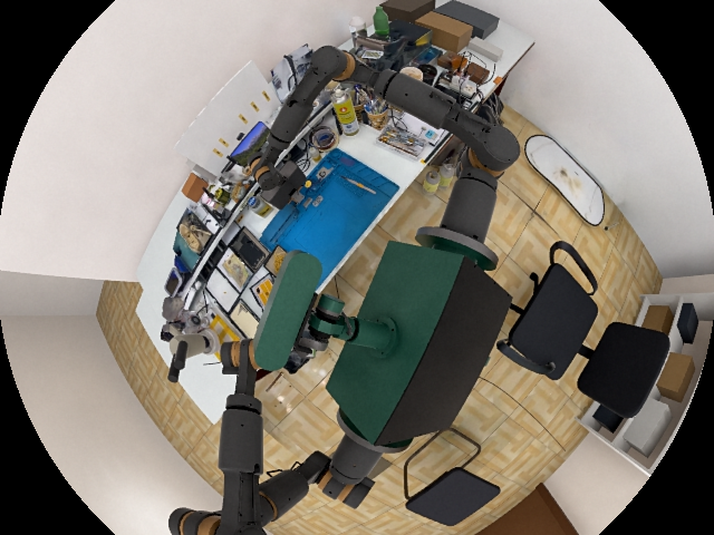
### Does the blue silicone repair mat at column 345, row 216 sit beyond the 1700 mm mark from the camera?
nope

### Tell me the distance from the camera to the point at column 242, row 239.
889 mm

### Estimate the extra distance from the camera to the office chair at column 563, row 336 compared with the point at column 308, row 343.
638 mm

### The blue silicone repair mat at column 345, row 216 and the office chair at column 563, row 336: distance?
1238 mm

